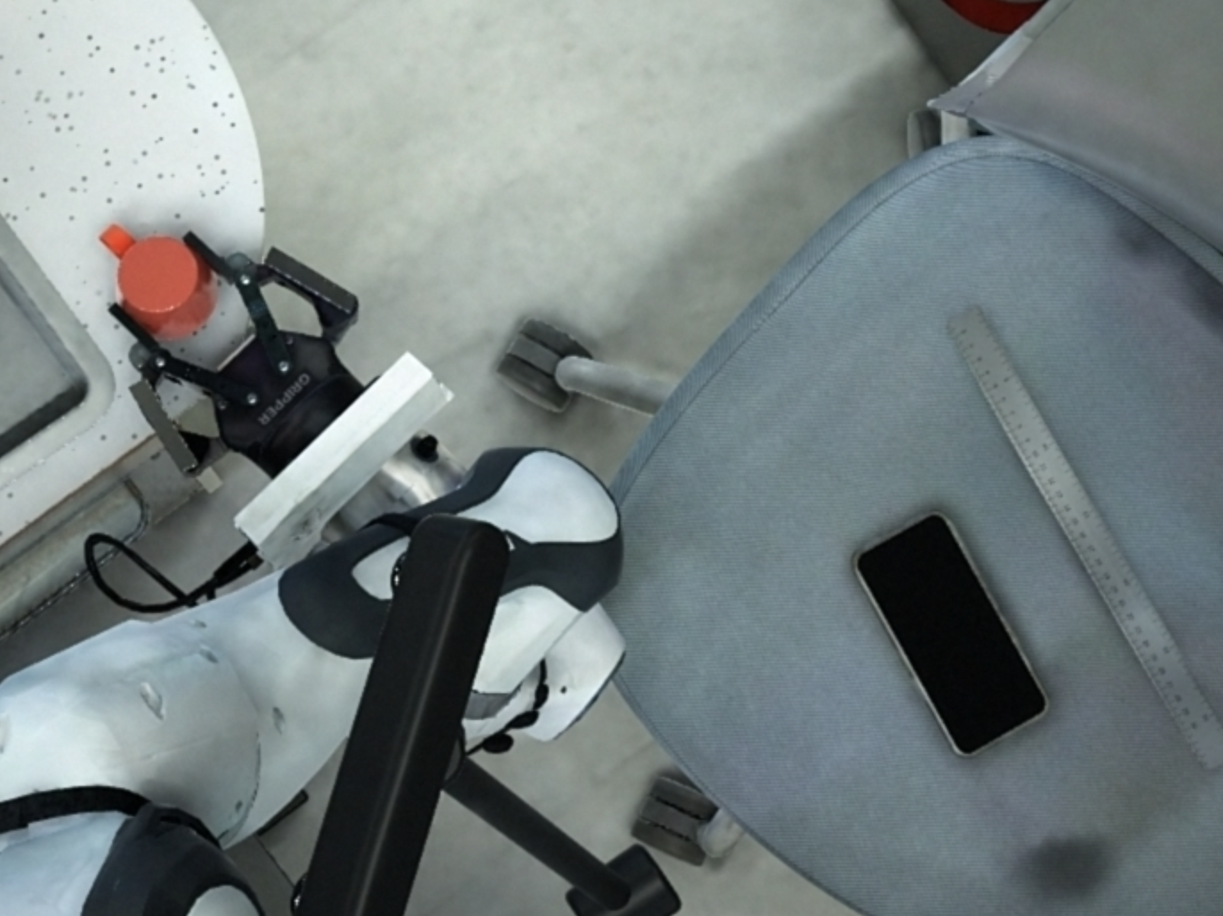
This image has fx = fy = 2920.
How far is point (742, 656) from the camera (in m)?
1.85
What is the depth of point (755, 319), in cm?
189.0
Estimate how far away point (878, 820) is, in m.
1.86
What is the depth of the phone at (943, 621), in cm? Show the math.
Real span ≈ 15.1 cm
Endpoints: (891, 529), (1008, 737)
Span in the image = √((1008 - 891)² + (737 - 529)²) = 239 px
Distance = focal length × real span / span in the image = 2920 × 15.1 / 239 = 184.5 cm
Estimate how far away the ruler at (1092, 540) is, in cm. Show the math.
Real span ≈ 33.5 cm
Endpoints: (961, 315), (1222, 763)
Span in the image = √((1222 - 961)² + (763 - 315)²) = 518 px
Distance = focal length × real span / span in the image = 2920 × 33.5 / 518 = 188.8 cm
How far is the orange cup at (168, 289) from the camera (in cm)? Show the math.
Real span ≈ 7.7 cm
Endpoints: (106, 228), (203, 324)
Span in the image = √((203 - 106)² + (324 - 228)²) = 136 px
Distance = focal length × real span / span in the image = 2920 × 7.7 / 136 = 165.3 cm
